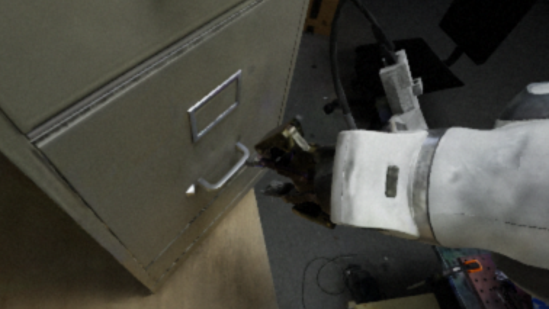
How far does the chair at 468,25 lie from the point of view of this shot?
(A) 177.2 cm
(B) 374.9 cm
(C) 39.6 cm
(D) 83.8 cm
(A) 177.2 cm
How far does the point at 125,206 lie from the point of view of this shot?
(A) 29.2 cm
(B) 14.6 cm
(A) 29.2 cm
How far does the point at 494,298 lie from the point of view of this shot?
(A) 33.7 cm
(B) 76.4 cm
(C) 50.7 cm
(B) 76.4 cm
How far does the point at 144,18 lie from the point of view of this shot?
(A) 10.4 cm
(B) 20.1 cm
(B) 20.1 cm
